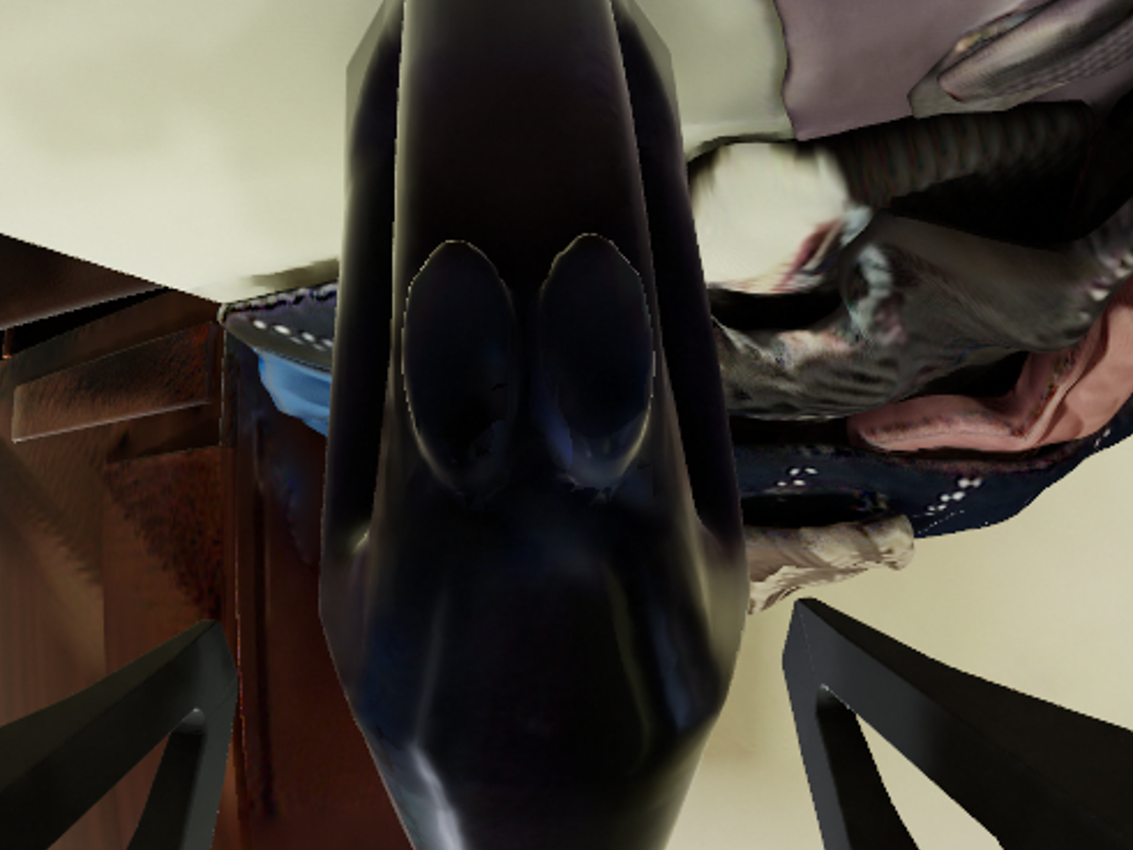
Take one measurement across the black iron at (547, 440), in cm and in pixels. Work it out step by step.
Actual span ≈ 7.7 cm
Opposite edges: (328, 440), (730, 440)
Apparent span = 730 - 328 = 402 px
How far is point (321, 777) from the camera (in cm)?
45.7
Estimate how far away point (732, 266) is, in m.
0.27
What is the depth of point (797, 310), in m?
0.33
